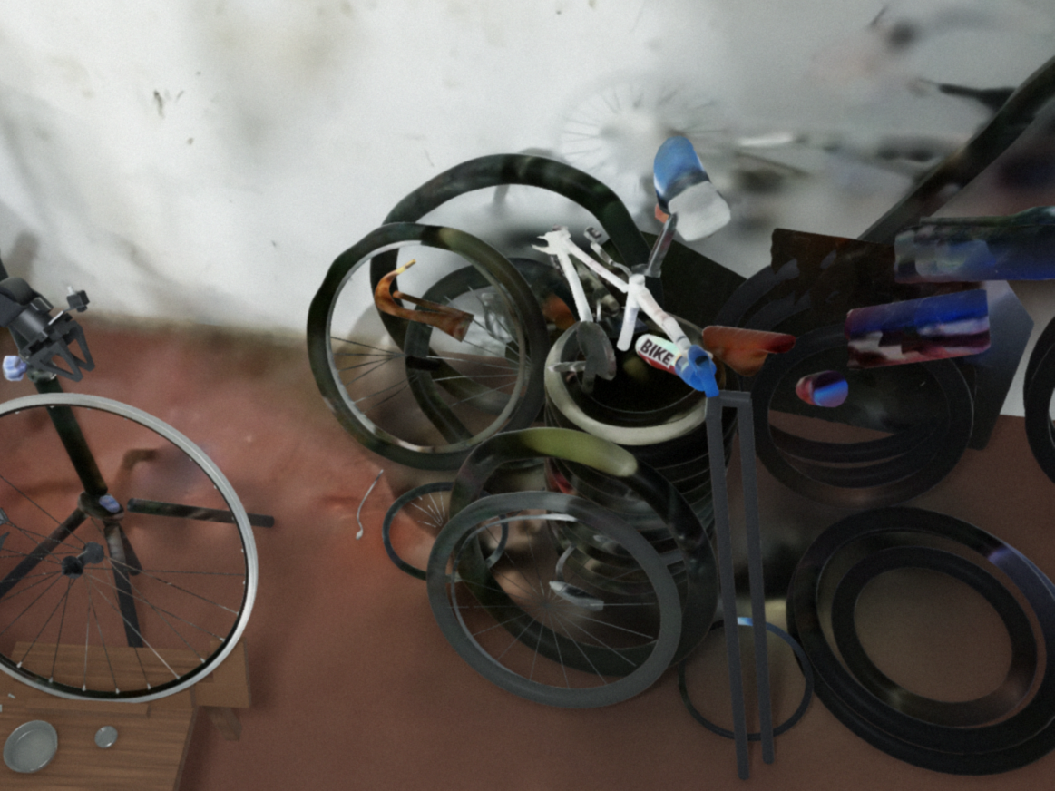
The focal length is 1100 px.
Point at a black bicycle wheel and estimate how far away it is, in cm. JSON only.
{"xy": [504, 269], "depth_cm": 267.2}
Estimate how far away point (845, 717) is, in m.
2.39
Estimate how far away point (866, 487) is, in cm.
281.0
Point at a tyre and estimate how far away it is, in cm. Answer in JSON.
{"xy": [856, 699], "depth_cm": 235.6}
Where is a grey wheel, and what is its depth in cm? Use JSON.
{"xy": [553, 694], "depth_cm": 245.0}
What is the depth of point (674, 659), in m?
2.35
